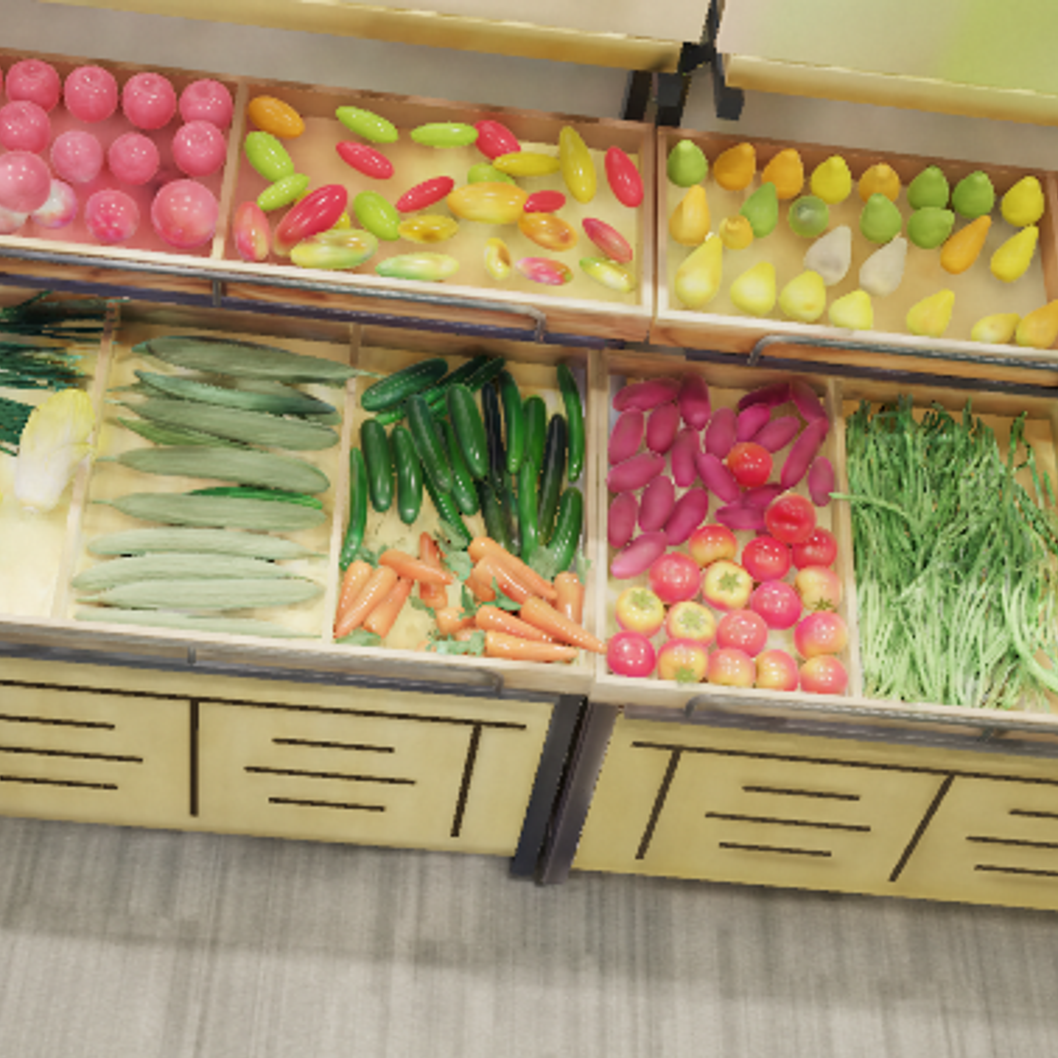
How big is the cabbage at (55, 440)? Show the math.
True size ≈ 16.9 cm
Opposite edges: (55, 395), (55, 506)
Size in pixels = 506 - 395 = 111 px
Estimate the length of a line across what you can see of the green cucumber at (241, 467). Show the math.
True size ≈ 32.2 cm
Opposite edges: (123, 452), (329, 479)
Size in pixels = √((329 - 123)² + (479 - 452)²) = 208 px
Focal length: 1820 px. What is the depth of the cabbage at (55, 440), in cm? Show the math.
Distance = focal length · true size / size in pixels = 1820 · 16.9 / 111 = 277.1 cm
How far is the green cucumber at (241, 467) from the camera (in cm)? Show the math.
Distance = focal length · true size / size in pixels = 1820 · 32.2 / 208 = 281.8 cm
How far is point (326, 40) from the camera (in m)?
2.678
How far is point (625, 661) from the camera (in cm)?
269.4
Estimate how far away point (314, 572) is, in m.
2.781
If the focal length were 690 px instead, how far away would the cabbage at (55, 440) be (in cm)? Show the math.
Distance = focal length · true size / size in pixels = 690 · 16.9 / 111 = 105.1 cm
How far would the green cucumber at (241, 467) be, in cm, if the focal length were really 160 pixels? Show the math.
Distance = focal length · true size / size in pixels = 160 · 32.2 / 208 = 24.8 cm
